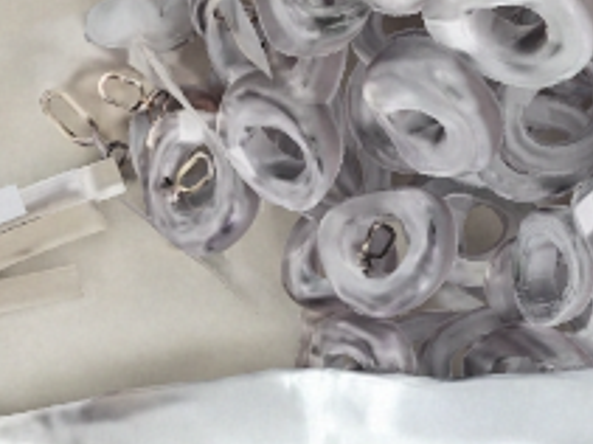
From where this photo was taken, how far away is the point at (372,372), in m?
1.113 metres.

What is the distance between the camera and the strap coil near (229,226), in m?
1.101 metres.

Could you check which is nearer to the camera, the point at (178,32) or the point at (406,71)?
The point at (406,71).

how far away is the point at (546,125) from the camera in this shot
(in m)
1.070 metres.

